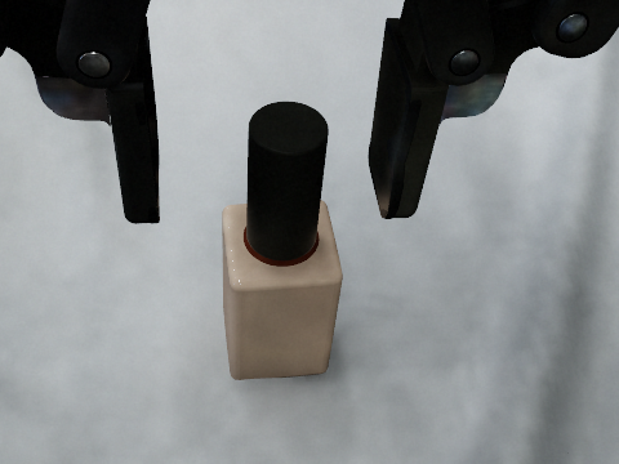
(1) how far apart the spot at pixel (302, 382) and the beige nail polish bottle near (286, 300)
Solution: 37 millimetres
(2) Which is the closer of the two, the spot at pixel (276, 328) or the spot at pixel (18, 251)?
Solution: The spot at pixel (276, 328)
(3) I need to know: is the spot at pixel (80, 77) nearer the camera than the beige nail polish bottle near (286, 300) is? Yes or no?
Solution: Yes
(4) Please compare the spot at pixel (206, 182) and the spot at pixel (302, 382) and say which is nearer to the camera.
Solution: The spot at pixel (302, 382)
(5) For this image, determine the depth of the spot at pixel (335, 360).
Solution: 231 millimetres
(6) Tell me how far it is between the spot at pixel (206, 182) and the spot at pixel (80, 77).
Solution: 135 millimetres
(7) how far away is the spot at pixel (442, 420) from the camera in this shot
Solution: 223 millimetres
